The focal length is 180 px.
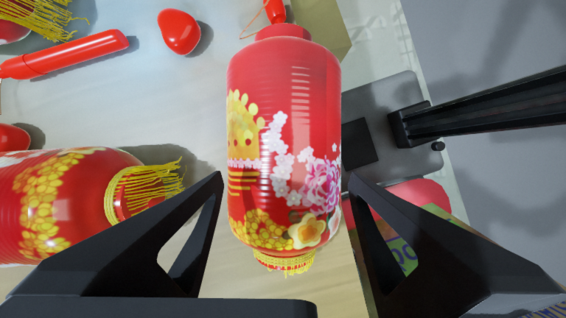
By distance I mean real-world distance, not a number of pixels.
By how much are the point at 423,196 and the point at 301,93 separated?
635 mm

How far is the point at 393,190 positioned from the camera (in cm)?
56.5

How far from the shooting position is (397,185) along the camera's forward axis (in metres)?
0.56

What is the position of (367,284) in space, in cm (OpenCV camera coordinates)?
(16.5, 24.6, 35.3)

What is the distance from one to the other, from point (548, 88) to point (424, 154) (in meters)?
0.49

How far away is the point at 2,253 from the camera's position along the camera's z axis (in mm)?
133

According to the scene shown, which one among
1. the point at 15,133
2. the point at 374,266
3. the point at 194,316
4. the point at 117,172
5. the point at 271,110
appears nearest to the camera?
the point at 194,316

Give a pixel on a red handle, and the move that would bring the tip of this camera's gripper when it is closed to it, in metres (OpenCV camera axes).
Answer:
(17,68), offset (-0.307, -0.116, 0.089)

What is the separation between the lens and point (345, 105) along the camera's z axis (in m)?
0.77

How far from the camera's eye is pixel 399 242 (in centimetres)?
43.9

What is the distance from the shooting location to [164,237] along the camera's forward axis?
0.07 meters

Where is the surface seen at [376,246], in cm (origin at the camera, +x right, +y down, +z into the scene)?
(4.9, 4.5, 9.4)

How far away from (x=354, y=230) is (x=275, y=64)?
1.867 feet

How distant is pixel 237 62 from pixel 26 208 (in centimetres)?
18.0

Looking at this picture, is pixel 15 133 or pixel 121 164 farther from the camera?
pixel 15 133

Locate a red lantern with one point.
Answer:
[278, 173]

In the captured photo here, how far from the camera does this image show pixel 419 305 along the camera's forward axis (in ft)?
0.20

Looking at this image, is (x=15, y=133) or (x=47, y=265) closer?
(x=47, y=265)

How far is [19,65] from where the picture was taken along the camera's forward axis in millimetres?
206
